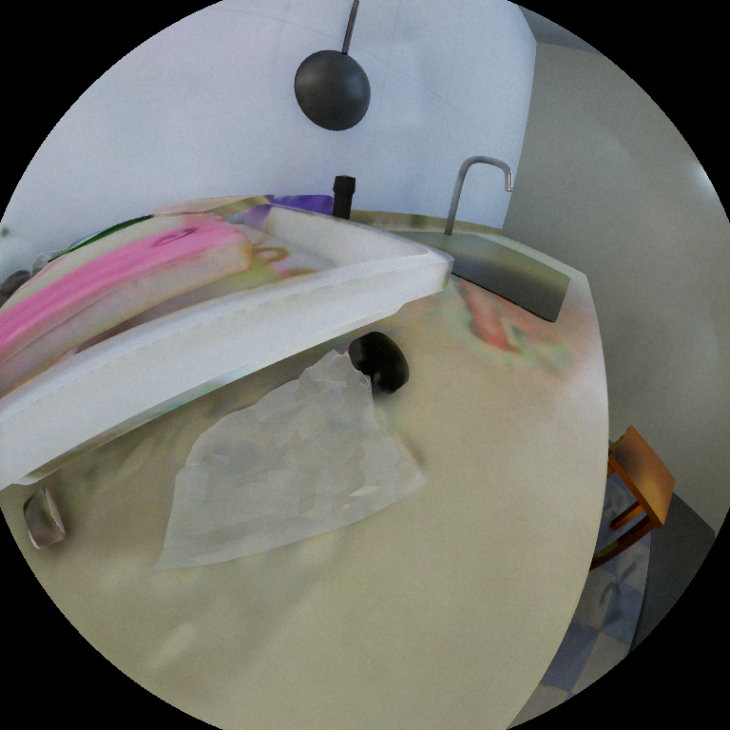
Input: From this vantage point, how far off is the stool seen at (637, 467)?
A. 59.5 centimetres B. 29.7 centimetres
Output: A
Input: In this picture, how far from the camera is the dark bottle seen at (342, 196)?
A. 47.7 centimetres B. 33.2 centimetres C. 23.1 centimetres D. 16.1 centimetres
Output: B
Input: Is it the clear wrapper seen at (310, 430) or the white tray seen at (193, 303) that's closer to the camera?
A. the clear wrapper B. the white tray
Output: A
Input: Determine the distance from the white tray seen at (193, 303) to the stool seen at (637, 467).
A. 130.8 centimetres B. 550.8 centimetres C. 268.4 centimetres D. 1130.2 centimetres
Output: A
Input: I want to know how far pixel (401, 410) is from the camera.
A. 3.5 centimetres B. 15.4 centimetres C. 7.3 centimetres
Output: B
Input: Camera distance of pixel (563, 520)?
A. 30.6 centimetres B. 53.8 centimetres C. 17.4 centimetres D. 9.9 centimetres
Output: D
